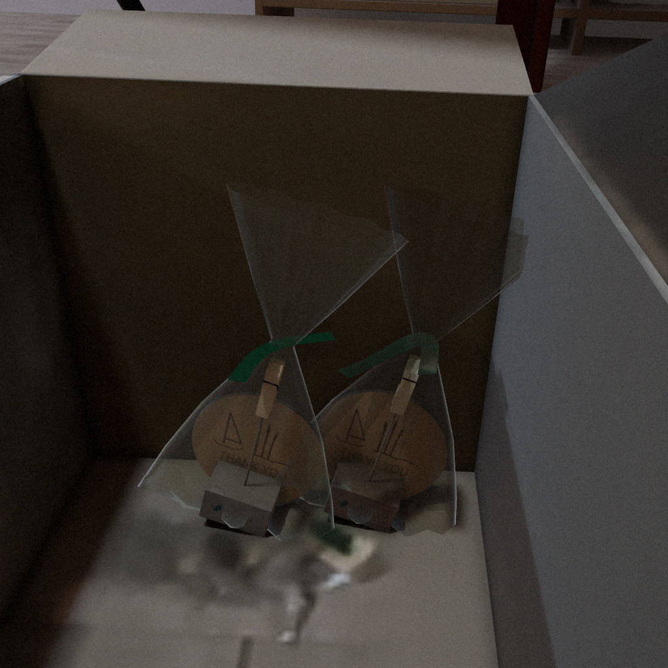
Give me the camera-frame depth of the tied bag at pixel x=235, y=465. 15.9 in or so.
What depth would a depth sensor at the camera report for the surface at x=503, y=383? 15.1 in.
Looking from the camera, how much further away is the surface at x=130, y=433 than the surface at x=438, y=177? It's 3.9 in farther away.
